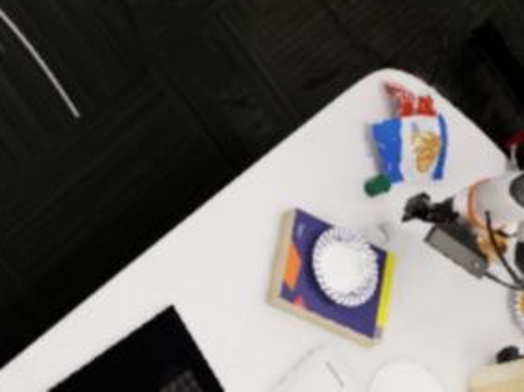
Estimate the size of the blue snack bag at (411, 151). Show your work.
Physical size ≈ 13.0 cm
Opposite edges: (408, 116), (414, 180)
Size in pixels = √((414 - 408)² + (180 - 116)²) = 64 px
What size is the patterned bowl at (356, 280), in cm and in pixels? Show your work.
Physical size ≈ 14.5 cm
Opposite edges: (345, 227), (345, 305)
Size in pixels = 305 - 227 = 78 px
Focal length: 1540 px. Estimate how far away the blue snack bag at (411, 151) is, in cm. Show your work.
Depth = focal length · physical size / size in pixels = 1540 · 13.0 / 64 = 312.8 cm
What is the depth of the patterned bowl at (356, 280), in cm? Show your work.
Depth = focal length · physical size / size in pixels = 1540 · 14.5 / 78 = 286.3 cm
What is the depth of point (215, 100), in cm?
385.5
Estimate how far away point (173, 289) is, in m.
2.678
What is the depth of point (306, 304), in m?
2.791
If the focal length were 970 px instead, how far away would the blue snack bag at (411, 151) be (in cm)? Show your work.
Depth = focal length · physical size / size in pixels = 970 · 13.0 / 64 = 197.0 cm
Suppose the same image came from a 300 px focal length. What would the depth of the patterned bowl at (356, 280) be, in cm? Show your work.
Depth = focal length · physical size / size in pixels = 300 · 14.5 / 78 = 55.8 cm
